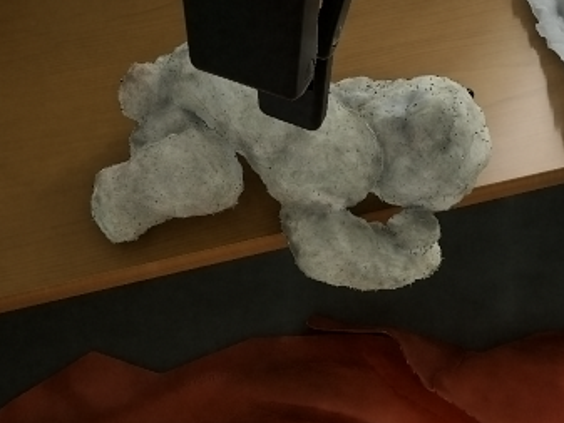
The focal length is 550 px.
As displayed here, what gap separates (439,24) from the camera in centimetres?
36.1

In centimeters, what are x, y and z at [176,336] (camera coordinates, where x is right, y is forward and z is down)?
(-9.3, 48.1, 11.0)

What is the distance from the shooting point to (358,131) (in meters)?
0.243

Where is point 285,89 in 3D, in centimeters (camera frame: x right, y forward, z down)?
(0.1, 11.9, -2.7)

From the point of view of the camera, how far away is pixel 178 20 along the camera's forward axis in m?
0.361

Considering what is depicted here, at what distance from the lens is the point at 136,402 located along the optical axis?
0.453 meters

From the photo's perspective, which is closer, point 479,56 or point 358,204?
point 358,204

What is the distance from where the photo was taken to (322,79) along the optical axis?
154 mm

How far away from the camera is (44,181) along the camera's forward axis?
0.303 m

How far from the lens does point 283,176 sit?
0.250 metres

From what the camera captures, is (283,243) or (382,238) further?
(283,243)

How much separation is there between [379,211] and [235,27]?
0.200m

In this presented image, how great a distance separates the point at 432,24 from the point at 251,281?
0.269m

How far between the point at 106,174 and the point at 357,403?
0.261 metres

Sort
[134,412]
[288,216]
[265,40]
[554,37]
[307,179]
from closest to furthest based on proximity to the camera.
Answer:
[265,40]
[307,179]
[288,216]
[554,37]
[134,412]

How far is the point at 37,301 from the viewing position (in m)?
0.289

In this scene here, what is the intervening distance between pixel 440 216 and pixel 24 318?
0.399 metres
